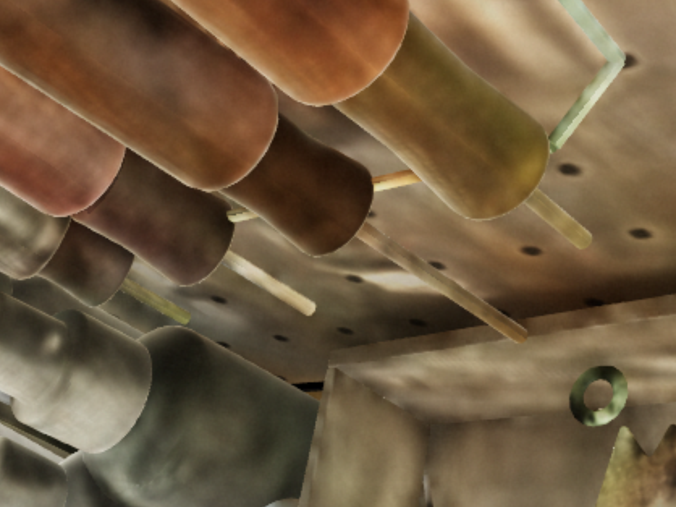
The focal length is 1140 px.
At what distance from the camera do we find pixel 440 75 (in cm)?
16.3

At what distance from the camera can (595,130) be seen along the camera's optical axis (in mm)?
205

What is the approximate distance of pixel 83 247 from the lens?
0.250 metres

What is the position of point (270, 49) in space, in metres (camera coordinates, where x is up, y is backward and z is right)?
(0.027, -0.149, -0.009)

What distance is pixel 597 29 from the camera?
17.5 cm

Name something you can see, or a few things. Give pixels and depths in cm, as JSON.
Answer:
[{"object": "dark bottle", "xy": [194, 400], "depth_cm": 28.2}]

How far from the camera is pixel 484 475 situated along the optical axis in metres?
0.299

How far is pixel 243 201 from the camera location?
0.647ft

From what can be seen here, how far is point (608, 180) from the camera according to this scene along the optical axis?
0.219 meters

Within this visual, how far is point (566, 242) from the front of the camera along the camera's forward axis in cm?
24.4

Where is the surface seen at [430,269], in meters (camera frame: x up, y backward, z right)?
(-0.003, -0.224, 0.018)
